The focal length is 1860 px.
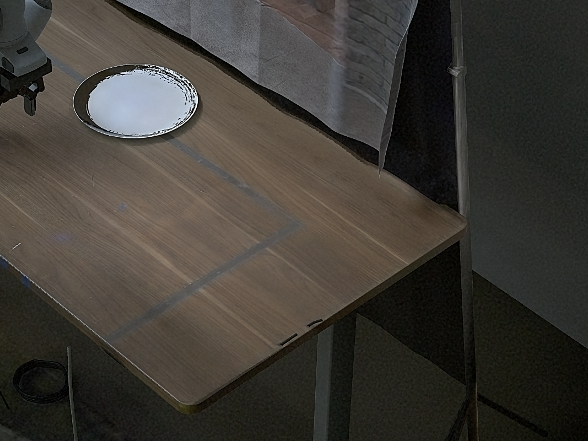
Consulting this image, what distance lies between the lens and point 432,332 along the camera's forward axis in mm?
3996

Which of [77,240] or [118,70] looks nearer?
[77,240]

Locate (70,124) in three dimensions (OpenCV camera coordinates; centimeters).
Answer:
(-46.3, -19.9, 385.1)

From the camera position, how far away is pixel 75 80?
3970mm

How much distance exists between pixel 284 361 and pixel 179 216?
3.345 feet

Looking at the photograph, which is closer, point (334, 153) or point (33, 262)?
point (33, 262)

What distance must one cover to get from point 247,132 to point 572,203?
38.31 inches

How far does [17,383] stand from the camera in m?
4.45

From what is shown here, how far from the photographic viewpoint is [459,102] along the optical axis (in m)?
3.49

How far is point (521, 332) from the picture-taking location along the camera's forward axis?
466.7 centimetres

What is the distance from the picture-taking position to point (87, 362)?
454.9cm

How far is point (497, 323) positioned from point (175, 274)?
4.613 ft

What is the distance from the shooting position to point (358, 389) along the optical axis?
450.1 cm

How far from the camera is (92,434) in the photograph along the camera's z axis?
4368 millimetres

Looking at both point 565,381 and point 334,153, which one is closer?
point 334,153

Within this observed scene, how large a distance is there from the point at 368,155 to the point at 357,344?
3.143 ft

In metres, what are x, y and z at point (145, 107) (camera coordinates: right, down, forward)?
(-0.312, -0.237, 3.898)

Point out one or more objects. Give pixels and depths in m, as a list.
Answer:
- white plate (107, 98): 3.917 m
